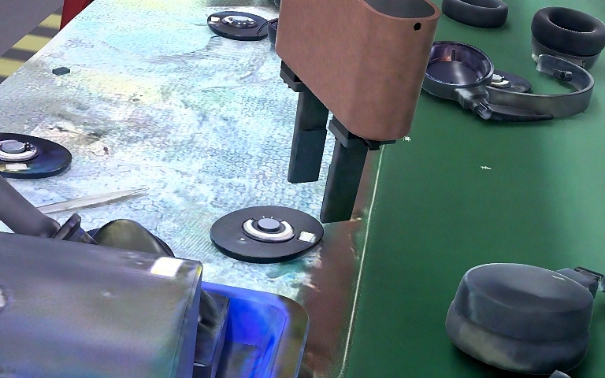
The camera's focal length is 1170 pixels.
**Question:** Range to the black speaker plate at 270,240 in millimetres?
**Answer:** roughly 891 millimeters

**Question:** How far is it from the point at 422,240 over to the black headphones at 550,317 in millimetres?
**Answer:** roughly 213 millimeters

**Question:** I'd like to know which is nearer the camera: the point at 405,142 or the black headphones at 550,317.
**Answer:** the black headphones at 550,317

**Question:** What's the camera depth reading for the point at 0,87 in millimetres?
**Answer:** roughly 1130 millimeters

**Question:** Tell me the distance from the viewpoint to the point at 199,286. Use millimetres.
**Answer:** roughly 641 millimeters

**Question:** Checking: how far is the point at 228,316 from my camera right now in millimetres?
**Answer:** roughly 761 millimeters

**Question:** distance camera the point at 422,240
Use millimetres.
**Answer:** roughly 944 millimeters

**Question:** Please report the distance between the lens and the point at 313,223. Use millimetres.
**Answer:** roughly 931 millimeters

